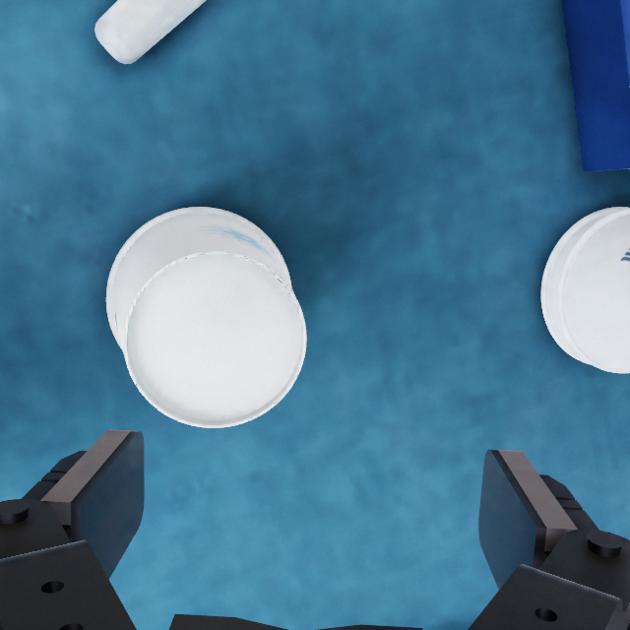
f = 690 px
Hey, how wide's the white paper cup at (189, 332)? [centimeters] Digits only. 5.2
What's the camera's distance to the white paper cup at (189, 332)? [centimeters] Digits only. 20.3
